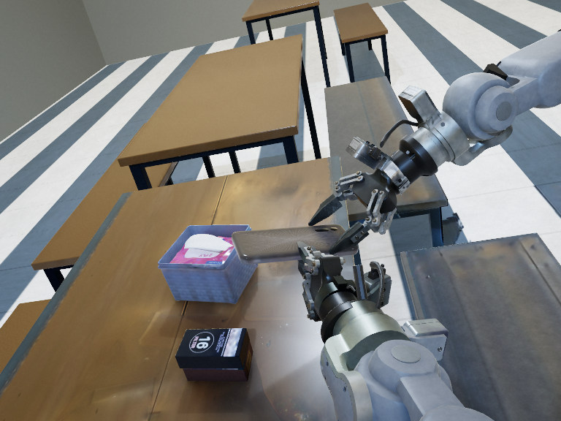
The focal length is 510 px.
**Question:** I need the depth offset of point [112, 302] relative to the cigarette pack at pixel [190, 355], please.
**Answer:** 9.6 inches

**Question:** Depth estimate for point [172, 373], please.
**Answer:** 30.1 inches

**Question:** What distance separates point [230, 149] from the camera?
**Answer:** 65.1 inches

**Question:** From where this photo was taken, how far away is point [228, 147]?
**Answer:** 65.0 inches

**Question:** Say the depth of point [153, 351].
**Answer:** 32.1 inches

